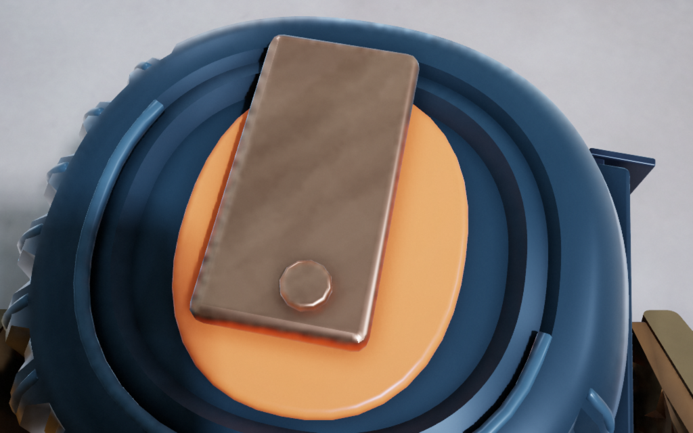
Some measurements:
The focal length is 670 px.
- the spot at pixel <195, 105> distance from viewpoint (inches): 3.1
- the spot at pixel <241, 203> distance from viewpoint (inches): 2.7
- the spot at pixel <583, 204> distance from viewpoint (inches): 2.9
